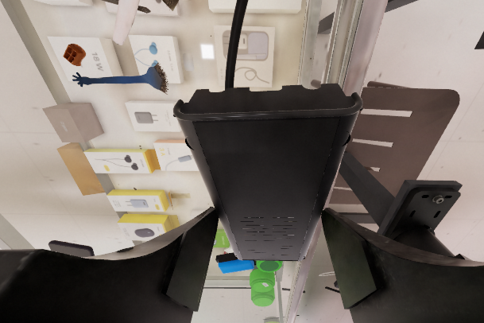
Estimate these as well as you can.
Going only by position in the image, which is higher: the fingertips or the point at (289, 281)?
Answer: The fingertips.
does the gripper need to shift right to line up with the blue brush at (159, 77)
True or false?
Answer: False.
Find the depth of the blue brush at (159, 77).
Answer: 20.6 cm.
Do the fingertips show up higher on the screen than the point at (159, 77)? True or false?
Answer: False.
